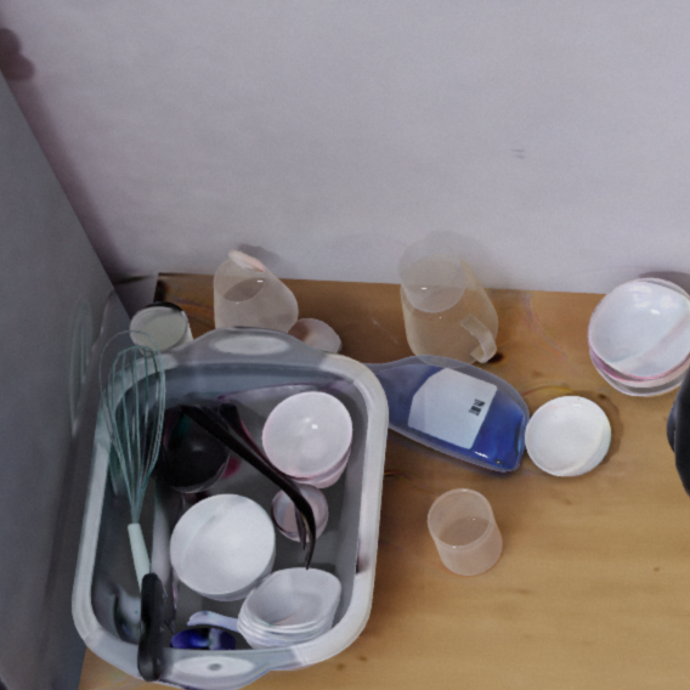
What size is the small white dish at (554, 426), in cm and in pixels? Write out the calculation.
True size ≈ 8.5 cm
Opposite edges: (525, 436), (610, 436)
Apparent size = 610 − 525 = 85 px
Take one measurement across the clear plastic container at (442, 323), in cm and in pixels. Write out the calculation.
True size ≈ 9.3 cm
Opposite edges: (407, 340), (490, 301)
Apparent size = √((490 − 407)² + (340 − 301)²) = 92 px
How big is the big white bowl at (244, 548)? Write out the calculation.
True size ≈ 10.6 cm
Opposite edges: (185, 584), (262, 507)
Apparent size = √((262 − 185)² + (584 − 507)²) = 109 px
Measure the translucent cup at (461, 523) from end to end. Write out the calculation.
True size ≈ 8.7 cm
Opposite edges: (450, 490), (479, 573)
Apparent size = √((479 − 450)² + (573 − 490)²) = 88 px
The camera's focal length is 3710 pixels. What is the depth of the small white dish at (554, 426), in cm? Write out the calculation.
Distance = focal length × true size ÷ apparent size = 3710 × 8.5 ÷ 85 = 371.0 cm
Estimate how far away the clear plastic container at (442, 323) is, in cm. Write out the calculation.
Distance = focal length × true size ÷ apparent size = 3710 × 9.3 ÷ 92 = 375.0 cm
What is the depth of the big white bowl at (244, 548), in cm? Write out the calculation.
Distance = focal length × true size ÷ apparent size = 3710 × 10.6 ÷ 109 = 360.8 cm
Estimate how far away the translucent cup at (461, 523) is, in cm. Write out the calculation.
Distance = focal length × true size ÷ apparent size = 3710 × 8.7 ÷ 88 = 366.8 cm
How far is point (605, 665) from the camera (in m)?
3.573
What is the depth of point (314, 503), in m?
3.664
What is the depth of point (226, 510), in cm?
365.2
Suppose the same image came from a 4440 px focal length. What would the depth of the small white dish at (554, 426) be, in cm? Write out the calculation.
Distance = focal length × true size ÷ apparent size = 4440 × 8.5 ÷ 85 = 444.0 cm
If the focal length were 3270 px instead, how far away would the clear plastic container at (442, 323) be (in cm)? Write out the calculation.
Distance = focal length × true size ÷ apparent size = 3270 × 9.3 ÷ 92 = 330.6 cm
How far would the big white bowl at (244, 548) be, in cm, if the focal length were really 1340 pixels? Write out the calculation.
Distance = focal length × true size ÷ apparent size = 1340 × 10.6 ÷ 109 = 130.3 cm
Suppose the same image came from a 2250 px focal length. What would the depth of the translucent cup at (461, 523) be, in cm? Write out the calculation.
Distance = focal length × true size ÷ apparent size = 2250 × 8.7 ÷ 88 = 222.4 cm
